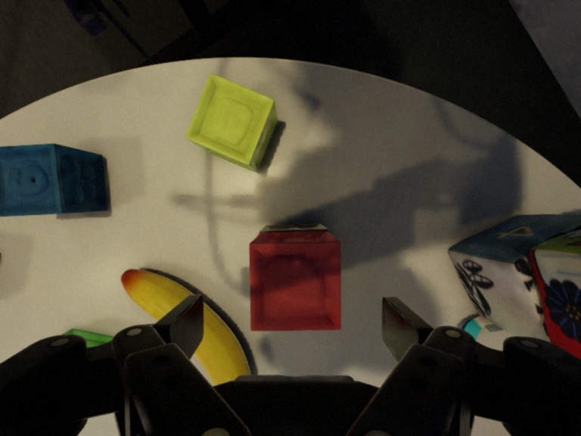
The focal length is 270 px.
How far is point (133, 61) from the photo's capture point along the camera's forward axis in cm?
97.6

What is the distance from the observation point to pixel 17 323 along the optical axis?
272mm

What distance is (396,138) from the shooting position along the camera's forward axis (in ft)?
0.843

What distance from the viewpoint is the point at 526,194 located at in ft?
0.849

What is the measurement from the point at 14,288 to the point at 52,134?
0.160 metres

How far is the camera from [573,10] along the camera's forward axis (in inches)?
31.80

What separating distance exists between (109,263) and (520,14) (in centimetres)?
140.9

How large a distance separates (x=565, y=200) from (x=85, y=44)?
4.551 ft

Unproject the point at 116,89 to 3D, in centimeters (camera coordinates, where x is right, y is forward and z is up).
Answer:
(-16.8, 25.7, 12.3)

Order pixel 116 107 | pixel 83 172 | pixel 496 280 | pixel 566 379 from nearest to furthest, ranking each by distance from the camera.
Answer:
pixel 566 379 → pixel 496 280 → pixel 83 172 → pixel 116 107

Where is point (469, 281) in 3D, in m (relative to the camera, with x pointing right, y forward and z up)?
(0.166, 0.247, -0.059)

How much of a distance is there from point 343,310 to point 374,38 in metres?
1.043

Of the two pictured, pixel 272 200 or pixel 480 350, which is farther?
pixel 272 200

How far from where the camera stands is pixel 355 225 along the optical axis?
26.2 cm

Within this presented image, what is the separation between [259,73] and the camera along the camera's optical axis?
0.836 ft

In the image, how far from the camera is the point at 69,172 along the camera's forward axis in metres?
0.222

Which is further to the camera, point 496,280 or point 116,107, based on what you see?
point 116,107

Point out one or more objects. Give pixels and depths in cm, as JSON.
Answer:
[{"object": "grey block", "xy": [279, 227], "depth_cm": 25.8}, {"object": "blue block", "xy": [68, 180], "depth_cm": 22.1}, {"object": "yellow-green block", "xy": [247, 135], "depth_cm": 21.0}, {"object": "red block", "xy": [280, 292], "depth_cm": 15.8}]
